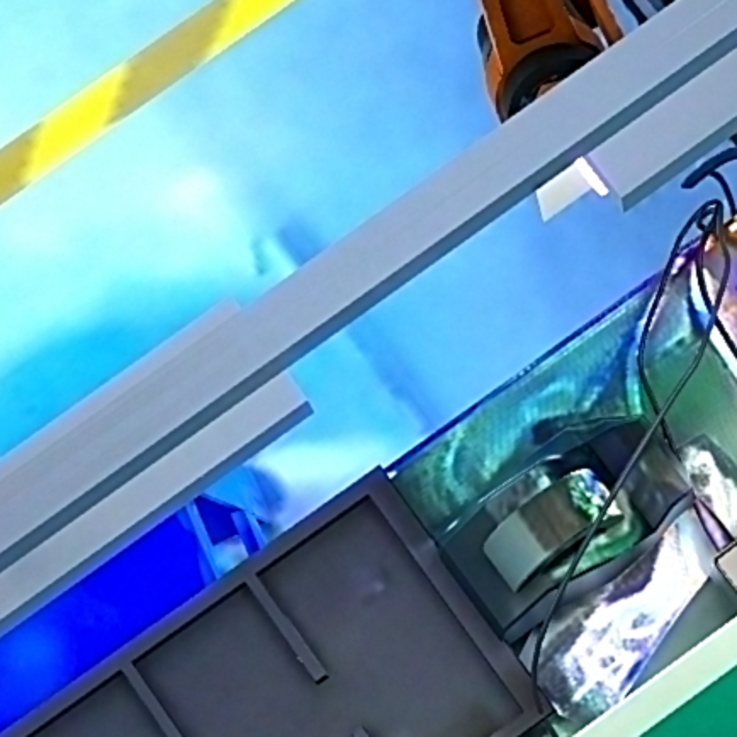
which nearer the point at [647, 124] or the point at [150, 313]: The point at [647, 124].
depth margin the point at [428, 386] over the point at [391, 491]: 0.78 m.
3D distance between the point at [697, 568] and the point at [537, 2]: 0.44 m.
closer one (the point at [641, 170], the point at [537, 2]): The point at [641, 170].
